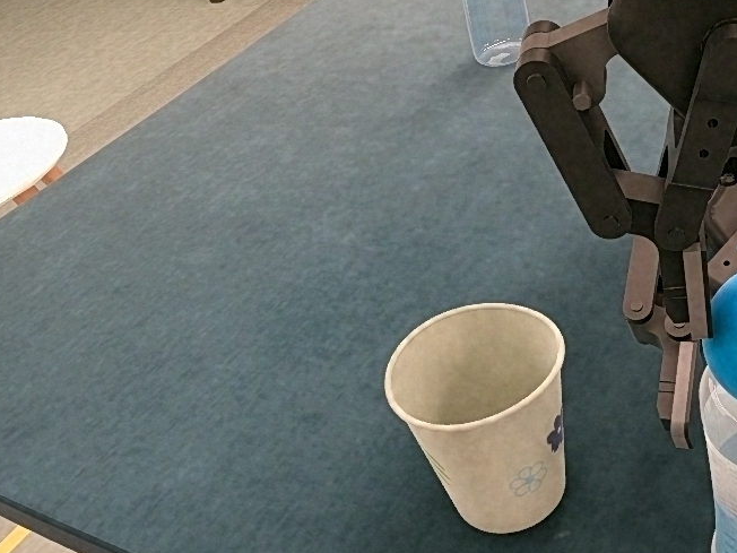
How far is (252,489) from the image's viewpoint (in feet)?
1.548

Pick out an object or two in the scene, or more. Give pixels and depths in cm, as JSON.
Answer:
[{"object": "paper cup", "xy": [465, 397], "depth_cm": 42.5}]

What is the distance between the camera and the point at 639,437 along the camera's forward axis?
41.9 cm

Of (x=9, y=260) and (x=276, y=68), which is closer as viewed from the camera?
(x=9, y=260)

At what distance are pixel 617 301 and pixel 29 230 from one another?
1.674ft

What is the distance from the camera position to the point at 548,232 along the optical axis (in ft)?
1.881

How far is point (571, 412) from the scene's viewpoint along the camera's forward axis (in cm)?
44.5

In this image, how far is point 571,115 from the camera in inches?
8.99

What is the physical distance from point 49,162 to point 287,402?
53.40 inches

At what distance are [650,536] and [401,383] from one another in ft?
0.413

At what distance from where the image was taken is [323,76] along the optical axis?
0.886m

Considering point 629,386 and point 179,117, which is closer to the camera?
point 629,386

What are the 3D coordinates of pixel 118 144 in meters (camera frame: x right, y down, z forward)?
(-0.231, -0.124, 0.887)

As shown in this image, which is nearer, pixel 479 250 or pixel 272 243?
pixel 479 250

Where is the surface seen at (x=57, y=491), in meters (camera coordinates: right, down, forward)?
(-0.166, 0.116, 0.517)

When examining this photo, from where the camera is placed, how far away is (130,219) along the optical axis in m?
0.753

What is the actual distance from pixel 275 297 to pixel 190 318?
0.058 metres

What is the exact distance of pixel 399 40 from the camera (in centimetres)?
90.9
